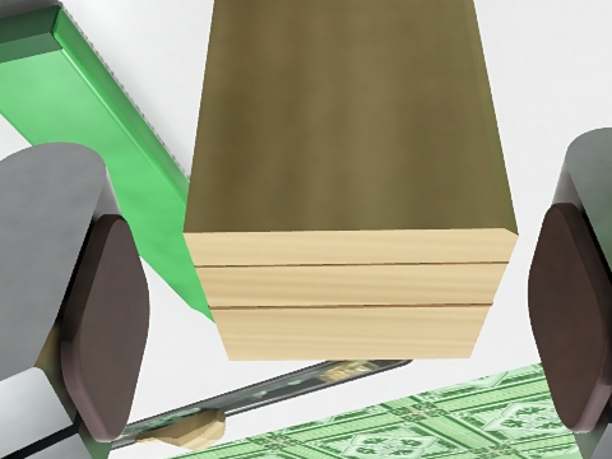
<question>Need depth of the pale rectangular wood block at <394, 203> from the camera. A rough figure will do. Say it as you would aloud.</question>
<answer>four inches</answer>
<question>Need depth of point <125, 253> from the camera. A rough figure will do. Say it as you would aloud.</question>
<answer>five inches</answer>
<question>Need depth of point <415, 309> from the camera. A rough figure will do. Say it as you would aloud.</question>
<answer>five inches</answer>
